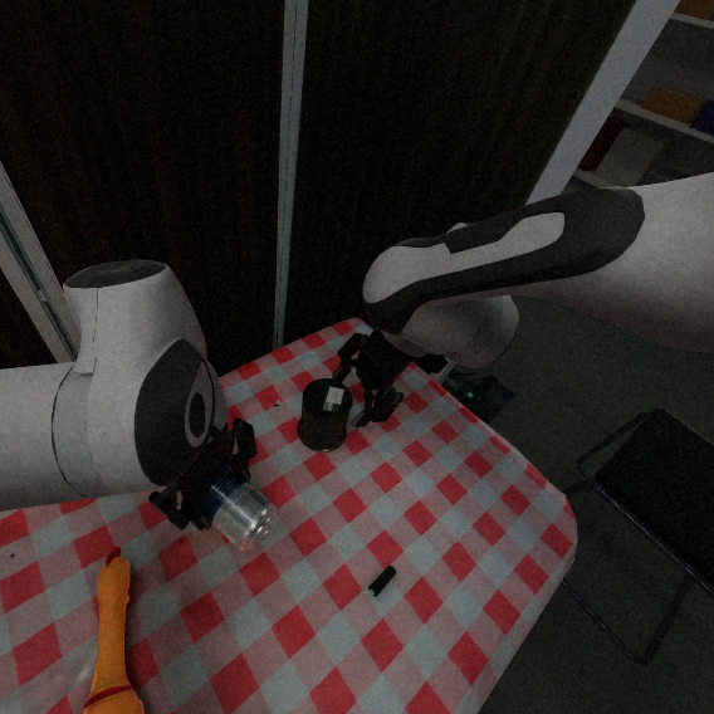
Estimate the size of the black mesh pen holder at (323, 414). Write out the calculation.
Actual size ≈ 12.9 cm
Opposite edges: (317, 451), (331, 378)
Size in pixels = sqrt((331 - 317)^2 + (451 - 378)^2) = 74 px
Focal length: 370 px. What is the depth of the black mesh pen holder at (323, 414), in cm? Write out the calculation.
Depth = focal length * actual size / size in pixels = 370 * 12.9 / 74 = 64.5 cm
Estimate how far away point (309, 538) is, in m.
0.547
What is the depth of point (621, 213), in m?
0.213
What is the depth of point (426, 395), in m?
0.770
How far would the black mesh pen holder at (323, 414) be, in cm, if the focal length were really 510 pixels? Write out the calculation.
Depth = focal length * actual size / size in pixels = 510 * 12.9 / 74 = 88.9 cm
